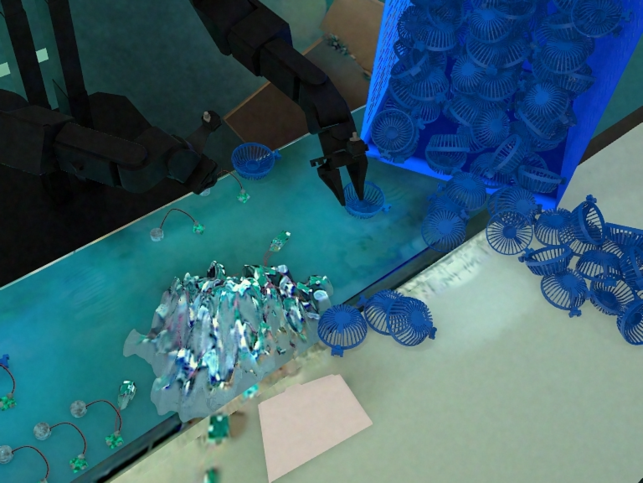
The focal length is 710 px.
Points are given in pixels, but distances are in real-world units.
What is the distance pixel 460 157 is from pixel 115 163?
706 millimetres

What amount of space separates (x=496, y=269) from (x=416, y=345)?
24.4 cm

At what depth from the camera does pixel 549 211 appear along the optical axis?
1.400 metres

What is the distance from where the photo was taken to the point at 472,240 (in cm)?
137.9

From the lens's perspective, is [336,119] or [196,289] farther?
[336,119]

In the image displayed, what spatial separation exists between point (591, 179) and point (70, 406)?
1.119 metres

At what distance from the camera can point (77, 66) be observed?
1.657 meters

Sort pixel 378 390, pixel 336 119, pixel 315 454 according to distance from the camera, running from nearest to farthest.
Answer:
pixel 315 454 → pixel 378 390 → pixel 336 119

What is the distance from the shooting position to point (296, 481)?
1.063 m

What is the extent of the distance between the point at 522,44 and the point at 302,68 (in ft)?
1.409

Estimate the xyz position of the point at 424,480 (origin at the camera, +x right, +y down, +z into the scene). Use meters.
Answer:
(0.158, 0.366, 1.088)

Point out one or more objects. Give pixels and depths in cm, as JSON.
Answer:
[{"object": "blue fan grille", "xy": [368, 210], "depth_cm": 141.7}, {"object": "pale pink sheet", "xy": [301, 423], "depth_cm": 111.0}]

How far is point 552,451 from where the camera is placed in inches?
44.92

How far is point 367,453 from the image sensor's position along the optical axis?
110.2cm

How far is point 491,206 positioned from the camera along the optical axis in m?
1.406

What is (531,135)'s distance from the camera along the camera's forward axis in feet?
4.801

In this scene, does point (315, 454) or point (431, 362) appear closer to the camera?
point (315, 454)

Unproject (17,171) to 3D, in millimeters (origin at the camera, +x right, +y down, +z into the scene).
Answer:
(-857, -197, 1995)
